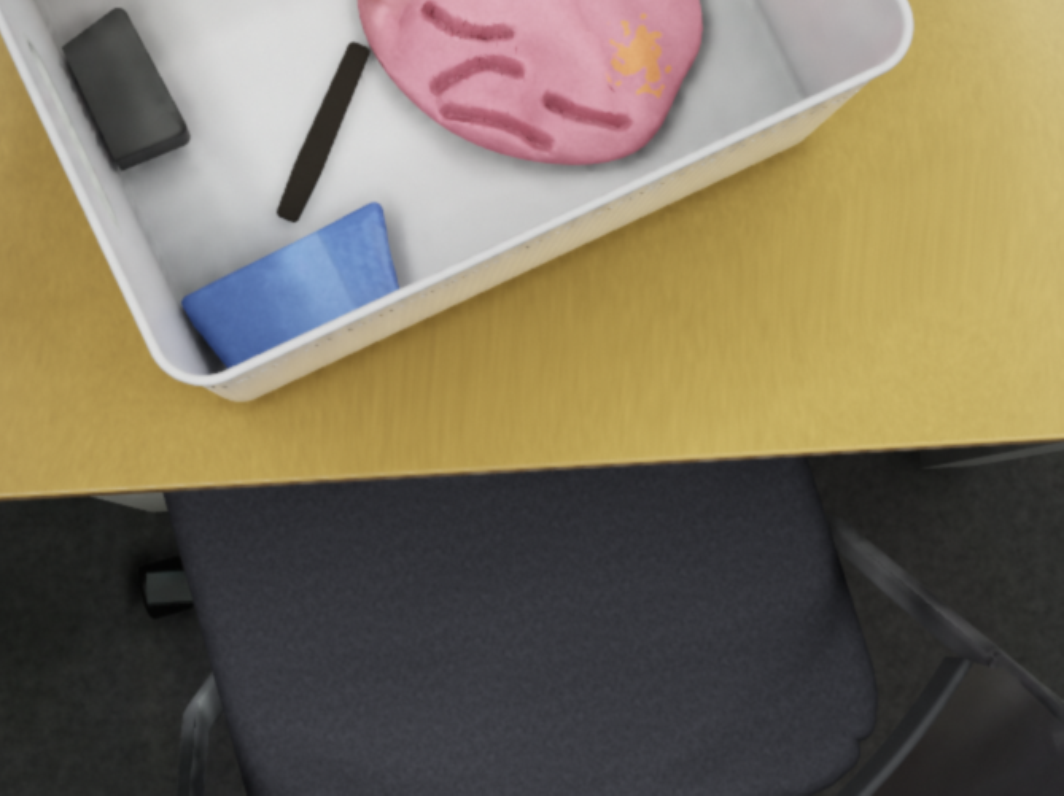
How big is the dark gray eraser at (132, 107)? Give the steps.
True span: about 7.5 cm
Edges: (91, 25), (157, 156)
Span in pixels = sqrt((157 - 91)^2 + (156 - 25)^2) = 147 px
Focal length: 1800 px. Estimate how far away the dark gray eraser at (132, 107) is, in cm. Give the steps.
Distance from the camera = focal length * true span / span in pixels = 1800 * 7.5 / 147 = 91.8 cm
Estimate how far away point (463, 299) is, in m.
0.951
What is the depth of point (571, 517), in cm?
119.7
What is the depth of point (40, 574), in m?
1.924
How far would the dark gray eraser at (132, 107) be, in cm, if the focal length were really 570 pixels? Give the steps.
Distance from the camera = focal length * true span / span in pixels = 570 * 7.5 / 147 = 29.1 cm
